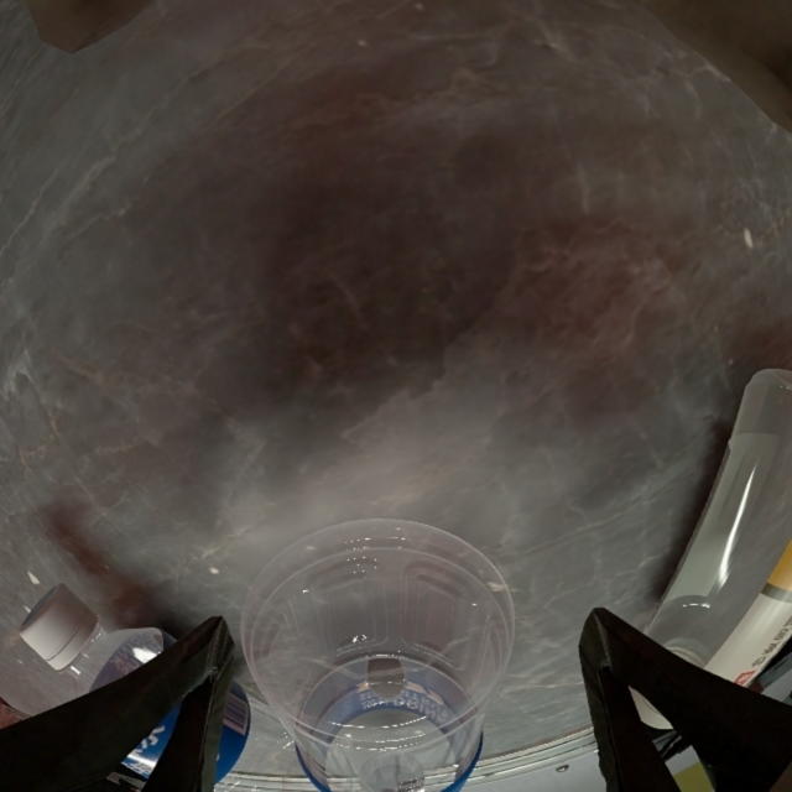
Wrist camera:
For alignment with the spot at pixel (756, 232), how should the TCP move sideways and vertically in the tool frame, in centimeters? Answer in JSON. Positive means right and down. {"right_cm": 10.9, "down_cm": -10.9}
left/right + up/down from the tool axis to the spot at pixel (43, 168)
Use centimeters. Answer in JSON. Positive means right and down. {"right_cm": -10.7, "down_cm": -12.7}
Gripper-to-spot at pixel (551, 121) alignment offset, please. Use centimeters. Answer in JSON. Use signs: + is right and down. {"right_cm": 3.3, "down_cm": -12.4}
